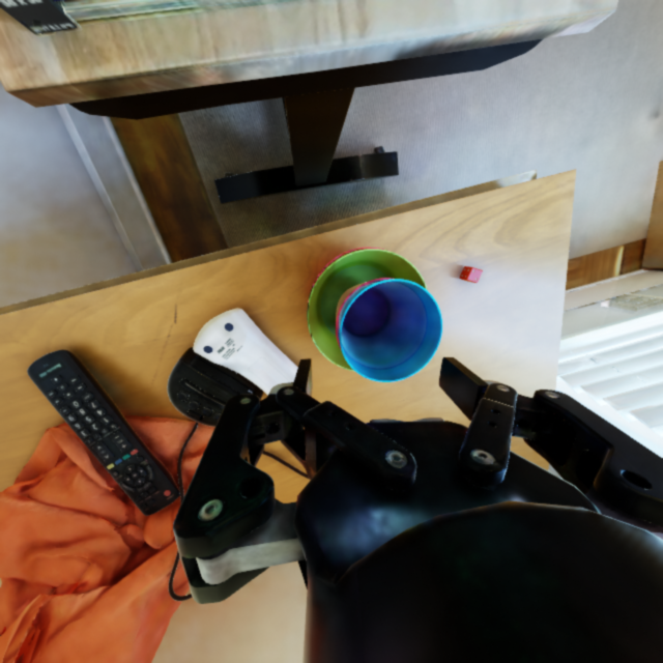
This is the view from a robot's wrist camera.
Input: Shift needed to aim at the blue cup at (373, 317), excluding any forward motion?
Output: right 1.7 cm / up 1.1 cm
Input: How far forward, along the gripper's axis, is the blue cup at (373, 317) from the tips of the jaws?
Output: 8.7 cm
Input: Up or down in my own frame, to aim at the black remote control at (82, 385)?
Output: down
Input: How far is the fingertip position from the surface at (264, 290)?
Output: 15.9 cm
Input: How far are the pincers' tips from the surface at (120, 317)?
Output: 28.1 cm
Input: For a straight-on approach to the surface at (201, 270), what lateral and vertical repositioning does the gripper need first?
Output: left 16.6 cm / up 5.8 cm
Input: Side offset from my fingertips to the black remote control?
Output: left 29.8 cm
